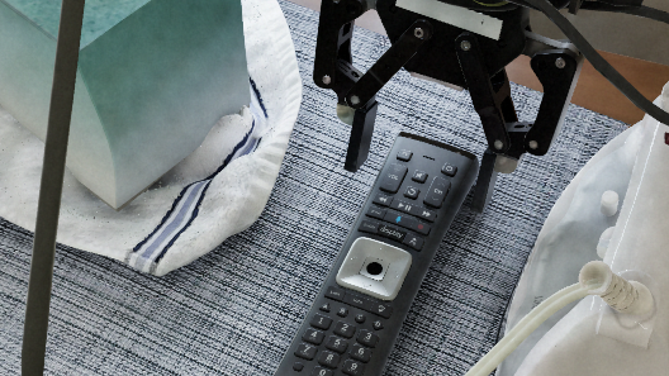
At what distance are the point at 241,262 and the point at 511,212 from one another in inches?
6.15

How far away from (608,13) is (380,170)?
10.17 inches

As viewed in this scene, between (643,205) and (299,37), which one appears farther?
(299,37)

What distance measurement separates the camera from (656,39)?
92.7cm

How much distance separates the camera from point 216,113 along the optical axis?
76.6cm

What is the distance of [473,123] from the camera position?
0.803m

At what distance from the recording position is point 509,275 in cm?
73.9

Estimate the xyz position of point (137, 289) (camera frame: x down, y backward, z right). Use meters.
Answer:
(0.055, -0.736, -0.108)

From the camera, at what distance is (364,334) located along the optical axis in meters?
0.682

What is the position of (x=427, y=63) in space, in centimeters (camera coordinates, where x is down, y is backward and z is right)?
(-6.6, -71.0, 4.9)

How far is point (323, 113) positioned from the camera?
2.664 ft

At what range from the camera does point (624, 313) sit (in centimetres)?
57.3

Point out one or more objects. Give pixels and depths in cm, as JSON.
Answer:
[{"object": "iron power cord", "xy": [509, 342], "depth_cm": 53.9}]

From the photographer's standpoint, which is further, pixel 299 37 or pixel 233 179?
pixel 299 37

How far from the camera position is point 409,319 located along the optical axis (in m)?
0.723

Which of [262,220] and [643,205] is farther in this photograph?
[262,220]

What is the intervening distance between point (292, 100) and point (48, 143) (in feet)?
1.729

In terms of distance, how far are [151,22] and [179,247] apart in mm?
129
